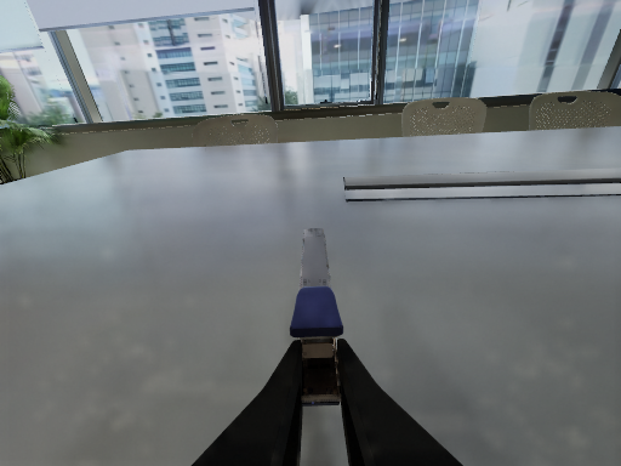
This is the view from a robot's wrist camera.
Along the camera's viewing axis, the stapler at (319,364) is 99mm out.
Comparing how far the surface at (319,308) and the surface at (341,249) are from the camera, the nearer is the surface at (319,308).
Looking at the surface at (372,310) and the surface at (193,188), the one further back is the surface at (193,188).
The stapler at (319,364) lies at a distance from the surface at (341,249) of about 208mm.
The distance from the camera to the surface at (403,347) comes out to 182mm.
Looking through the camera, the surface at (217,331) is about 204mm away.
